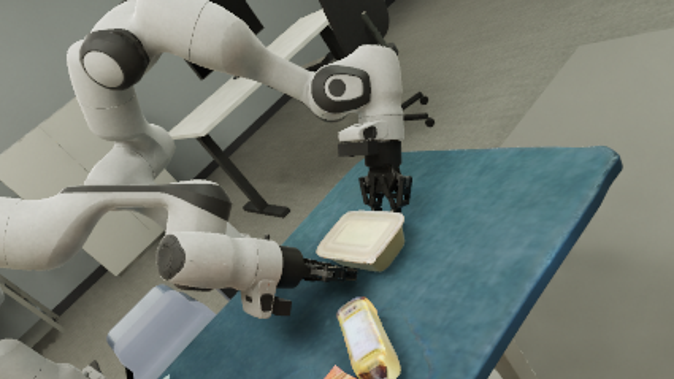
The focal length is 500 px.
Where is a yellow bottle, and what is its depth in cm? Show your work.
Position in the image: (373, 343)
Opposite edges: (347, 351), (385, 334)
Size in pixels = √((385 - 347)² + (351 - 334)²) = 42 px
Physical size ≈ 6.2 cm
Depth = focal length · physical size / size in pixels = 500 · 6.2 / 42 = 73.8 cm
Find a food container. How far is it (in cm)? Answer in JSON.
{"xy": [387, 256], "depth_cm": 93.2}
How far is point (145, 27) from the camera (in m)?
0.867
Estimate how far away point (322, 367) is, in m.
0.850
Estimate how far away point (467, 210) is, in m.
0.947
